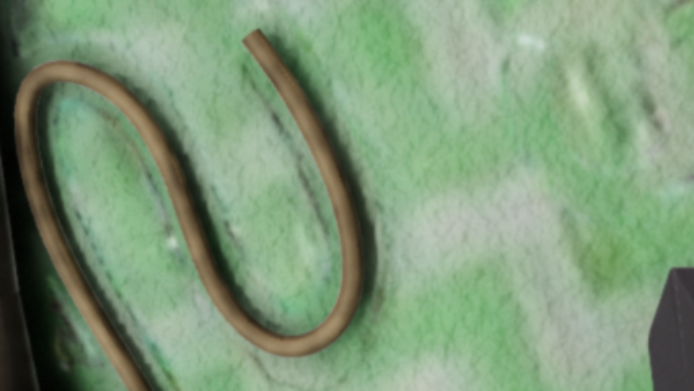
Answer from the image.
Measure the straight-line distance from the point at (321, 136) to the point at (10, 297). (Unit: centimetres)
8.5 cm
Depth reading at the point at (106, 83)? (Unit: centimetres)
25.2 cm
Tell me the distance from the viewpoint to the point at (98, 69). (Unit: centimetres)
25.5 cm
Checking: how far is the point at (267, 59) from the point at (98, 69)? (Unit: centimetres)
4.3 cm
